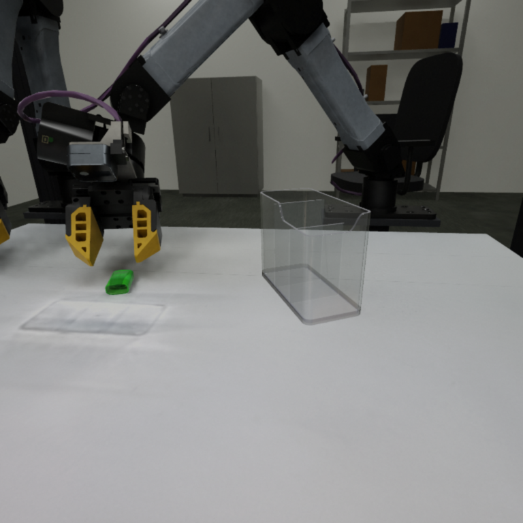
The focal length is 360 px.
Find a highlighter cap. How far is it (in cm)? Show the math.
Pixel: (124, 276)
Edge pixels: (110, 277), (129, 287)
Apparent size = sqrt((129 - 110)^2 + (287 - 277)^2) = 21 px
Actual size ≈ 2.4 cm
Depth = focal length * actual size / apparent size = 360 * 2.4 / 21 = 41.1 cm
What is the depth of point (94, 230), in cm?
41.2
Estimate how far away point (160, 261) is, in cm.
48.6
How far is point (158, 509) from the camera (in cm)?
17.6
